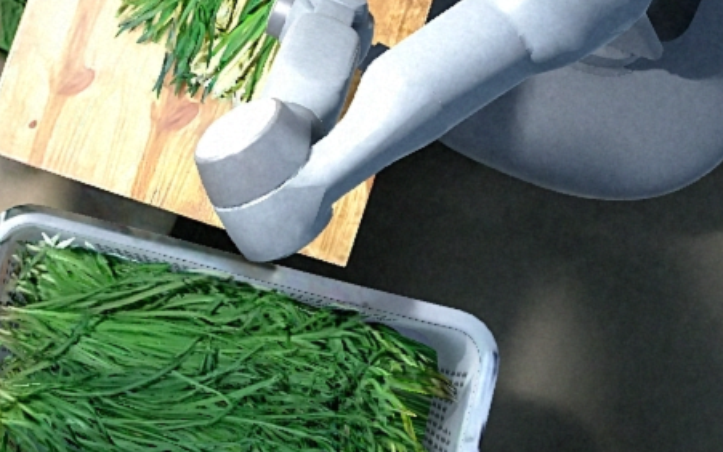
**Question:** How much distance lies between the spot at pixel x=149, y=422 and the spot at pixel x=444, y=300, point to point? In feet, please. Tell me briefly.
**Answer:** Between the spot at pixel x=149, y=422 and the spot at pixel x=444, y=300, the distance is 1.8ft.

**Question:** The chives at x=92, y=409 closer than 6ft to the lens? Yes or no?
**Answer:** No.

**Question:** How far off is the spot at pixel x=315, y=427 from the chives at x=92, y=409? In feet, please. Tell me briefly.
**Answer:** The 3D distance between the chives at x=92, y=409 and the spot at pixel x=315, y=427 comes to 1.0ft.

